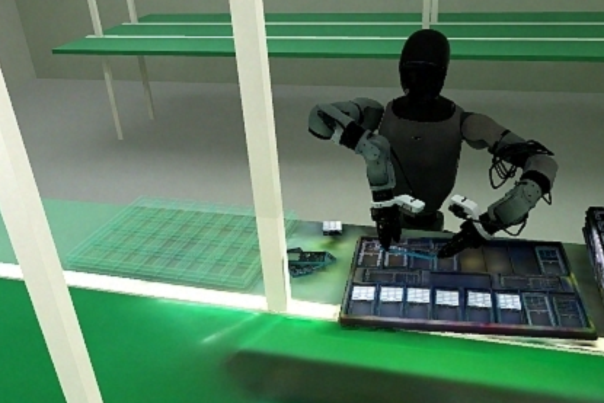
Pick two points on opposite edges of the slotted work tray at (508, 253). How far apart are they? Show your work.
True size ≈ 52.3 cm
Opposite edges: (348, 279), (580, 291)
Size in pixels = √((580 − 348)² + (291 − 279)²) = 232 px
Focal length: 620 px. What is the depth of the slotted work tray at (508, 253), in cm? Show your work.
Distance = focal length × true size / size in pixels = 620 × 52.3 / 232 = 139.8 cm
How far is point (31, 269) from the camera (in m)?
0.829
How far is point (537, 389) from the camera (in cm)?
114.1
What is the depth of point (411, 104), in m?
1.499
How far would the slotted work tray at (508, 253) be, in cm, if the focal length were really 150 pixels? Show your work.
Distance = focal length × true size / size in pixels = 150 × 52.3 / 232 = 33.8 cm
